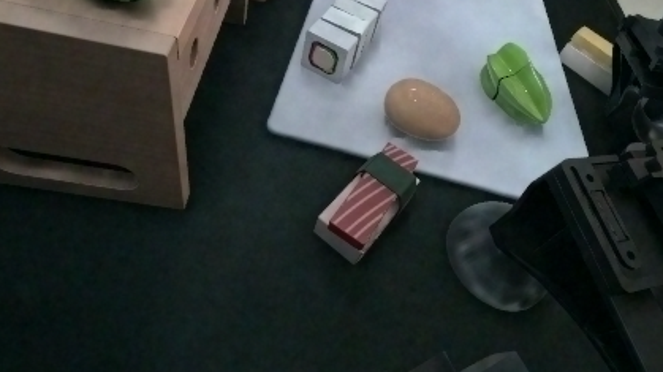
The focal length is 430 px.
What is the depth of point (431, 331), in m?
0.256
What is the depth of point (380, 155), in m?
0.284
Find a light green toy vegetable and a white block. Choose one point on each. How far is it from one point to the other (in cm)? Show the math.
Light green toy vegetable: pixel (535, 103), depth ~ 36.3 cm
White block: pixel (336, 53), depth ~ 34.0 cm
Difference across the image ~ 17.1 cm
Depth difference = 36.3 - 34.0 = 2.3 cm
Distance = sqrt(difference across the image**2 + depth difference**2) = sqrt(17.1**2 + 2.3**2) = 17.3 cm
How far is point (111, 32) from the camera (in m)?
0.171
